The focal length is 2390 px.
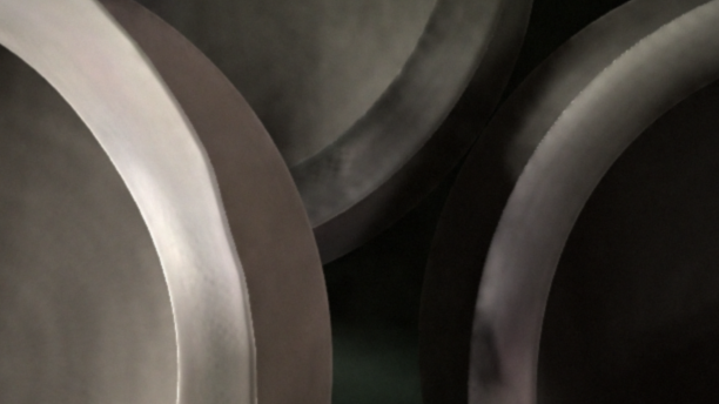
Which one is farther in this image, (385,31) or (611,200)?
(385,31)

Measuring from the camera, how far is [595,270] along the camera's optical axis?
1.955 ft

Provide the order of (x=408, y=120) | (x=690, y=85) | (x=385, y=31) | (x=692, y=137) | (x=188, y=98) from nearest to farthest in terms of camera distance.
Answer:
(x=188, y=98) → (x=690, y=85) → (x=408, y=120) → (x=692, y=137) → (x=385, y=31)

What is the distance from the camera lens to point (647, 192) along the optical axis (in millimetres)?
595

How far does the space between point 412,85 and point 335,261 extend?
0.112 m

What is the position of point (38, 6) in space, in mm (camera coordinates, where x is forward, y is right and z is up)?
(432, -58, 35)

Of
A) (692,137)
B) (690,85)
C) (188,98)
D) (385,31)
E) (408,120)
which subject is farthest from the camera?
(385,31)

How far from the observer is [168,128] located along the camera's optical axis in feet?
1.409

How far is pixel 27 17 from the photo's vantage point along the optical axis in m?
0.434

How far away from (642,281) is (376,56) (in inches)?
3.65

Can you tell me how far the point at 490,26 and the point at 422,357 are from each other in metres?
0.082

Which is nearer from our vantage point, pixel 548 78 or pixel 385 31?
pixel 548 78

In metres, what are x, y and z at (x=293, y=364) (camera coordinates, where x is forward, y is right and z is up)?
(0.470, -0.013, -0.032)

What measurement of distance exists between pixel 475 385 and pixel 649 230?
0.113 metres

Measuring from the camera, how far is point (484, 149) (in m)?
0.556

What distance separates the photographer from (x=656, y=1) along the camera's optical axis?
0.554m

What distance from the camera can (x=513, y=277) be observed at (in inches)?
19.70

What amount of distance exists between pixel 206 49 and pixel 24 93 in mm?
130

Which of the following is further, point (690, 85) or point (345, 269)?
point (345, 269)

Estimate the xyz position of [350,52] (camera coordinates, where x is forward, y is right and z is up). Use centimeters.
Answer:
(63.4, -0.2, 4.0)

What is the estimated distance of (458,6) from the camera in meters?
0.540

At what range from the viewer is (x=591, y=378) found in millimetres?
598

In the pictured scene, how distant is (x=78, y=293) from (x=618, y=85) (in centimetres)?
12.8
